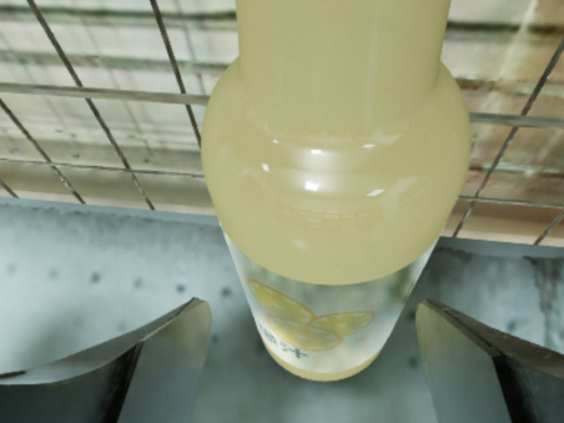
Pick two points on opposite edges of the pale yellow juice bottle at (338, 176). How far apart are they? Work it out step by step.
Actual size ≈ 5.5 cm
Edge pixels: (204, 176), (466, 176)
Size in pixels = 466 − 204 = 262 px
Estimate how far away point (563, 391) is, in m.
0.07
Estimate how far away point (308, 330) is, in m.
0.12
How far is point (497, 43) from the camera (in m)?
0.20
